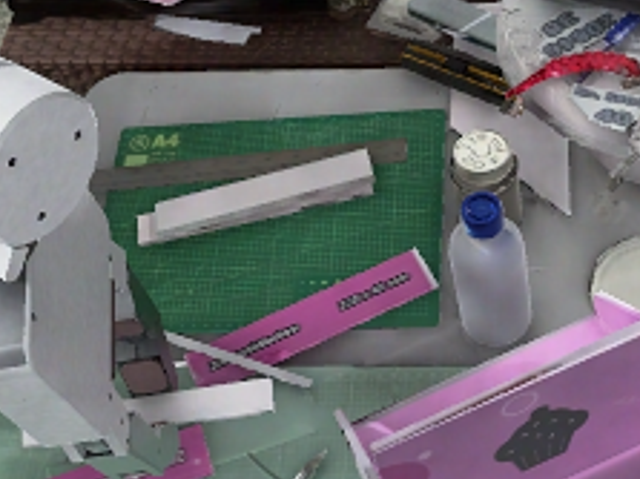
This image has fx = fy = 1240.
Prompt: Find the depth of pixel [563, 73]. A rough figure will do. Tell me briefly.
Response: 89 centimetres or so.

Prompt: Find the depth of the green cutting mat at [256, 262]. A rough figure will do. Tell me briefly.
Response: 105 centimetres or so.

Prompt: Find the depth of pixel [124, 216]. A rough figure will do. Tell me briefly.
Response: 111 centimetres or so.

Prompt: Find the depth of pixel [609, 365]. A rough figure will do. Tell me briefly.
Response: 65 centimetres or so.

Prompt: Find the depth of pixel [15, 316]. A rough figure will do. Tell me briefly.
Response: 65 centimetres or so.

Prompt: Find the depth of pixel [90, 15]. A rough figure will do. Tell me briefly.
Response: 132 centimetres or so.

